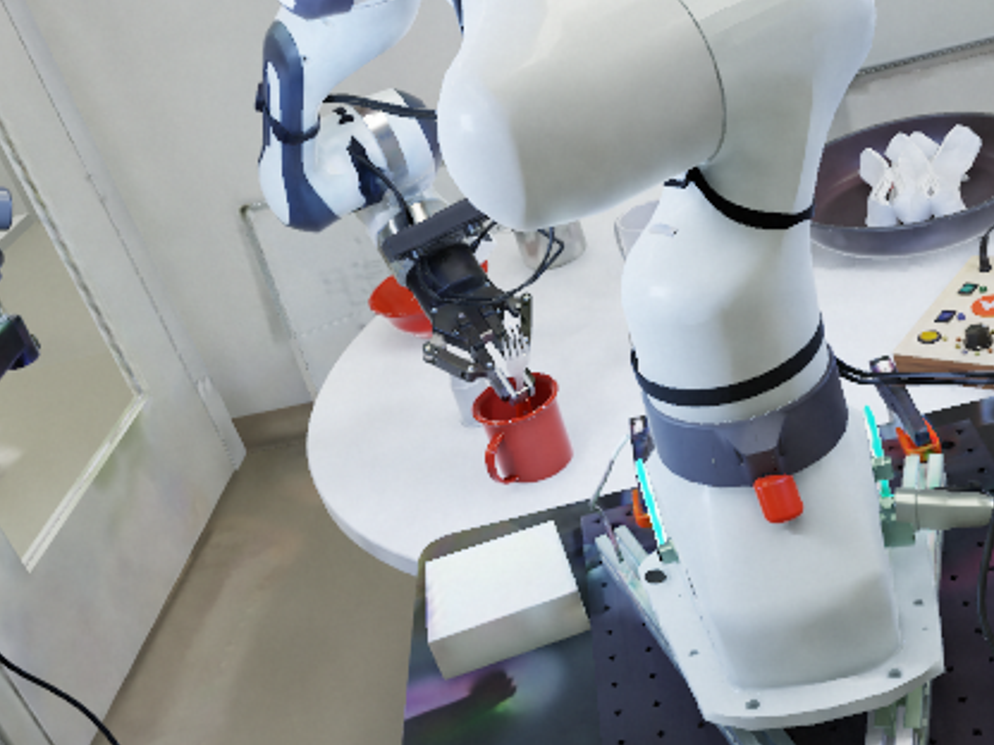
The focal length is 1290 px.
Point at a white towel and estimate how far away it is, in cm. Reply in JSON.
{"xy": [906, 180], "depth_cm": 151.2}
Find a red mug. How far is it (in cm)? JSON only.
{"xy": [534, 457], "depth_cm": 128.1}
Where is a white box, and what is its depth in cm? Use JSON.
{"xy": [479, 600], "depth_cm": 91.8}
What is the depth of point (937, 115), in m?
1.63
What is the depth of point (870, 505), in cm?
73.7
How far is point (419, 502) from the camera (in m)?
1.33
